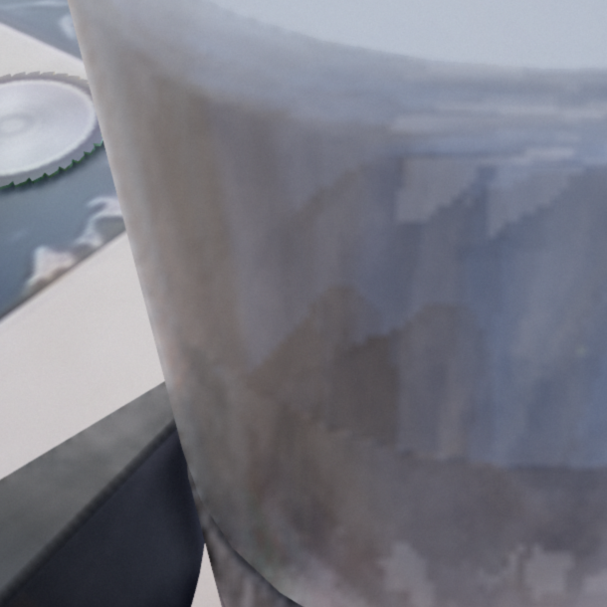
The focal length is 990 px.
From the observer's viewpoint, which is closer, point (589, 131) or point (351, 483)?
point (589, 131)

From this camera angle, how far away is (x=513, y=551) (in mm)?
61

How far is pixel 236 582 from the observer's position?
8.6 cm

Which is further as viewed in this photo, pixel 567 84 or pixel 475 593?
pixel 475 593

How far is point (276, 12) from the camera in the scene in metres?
0.04

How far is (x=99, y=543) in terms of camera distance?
3.03 inches

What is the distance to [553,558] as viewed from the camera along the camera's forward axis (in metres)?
0.06

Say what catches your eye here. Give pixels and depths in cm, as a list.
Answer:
- silver circular saw blade [14, 113]: 55.8 cm

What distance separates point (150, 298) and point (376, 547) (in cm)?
2.2

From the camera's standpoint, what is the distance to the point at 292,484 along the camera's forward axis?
2.55 inches

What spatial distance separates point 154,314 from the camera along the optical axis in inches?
2.71

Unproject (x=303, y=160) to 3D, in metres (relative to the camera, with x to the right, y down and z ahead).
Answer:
(0.000, -0.006, 0.044)

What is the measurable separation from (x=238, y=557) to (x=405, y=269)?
0.146ft

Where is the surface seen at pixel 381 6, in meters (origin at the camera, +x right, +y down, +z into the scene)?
(0.004, -0.014, 0.045)

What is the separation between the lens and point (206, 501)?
0.269ft
